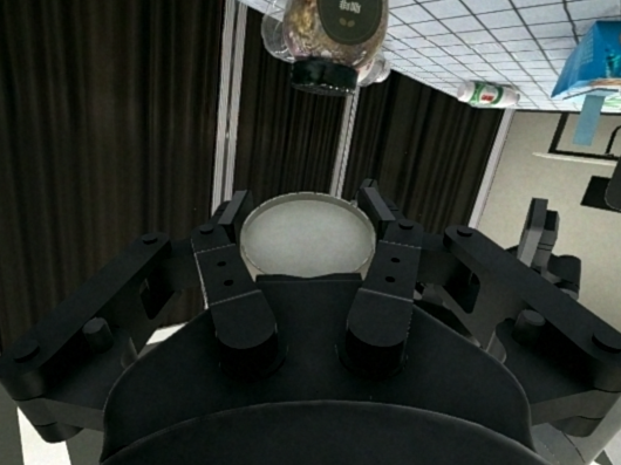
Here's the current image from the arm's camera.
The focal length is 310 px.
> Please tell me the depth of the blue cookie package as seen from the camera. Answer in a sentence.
The camera sees the blue cookie package at a depth of 29.8 cm.
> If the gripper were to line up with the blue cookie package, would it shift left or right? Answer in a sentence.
The blue cookie package lies to the gripper's right.
